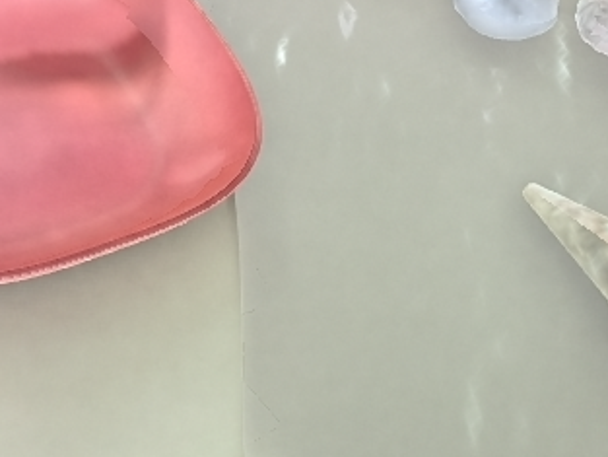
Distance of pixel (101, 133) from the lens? Approx. 29.9 centimeters
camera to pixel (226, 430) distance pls Approx. 25.1 centimeters
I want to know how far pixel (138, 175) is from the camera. Approx. 29.2 centimeters
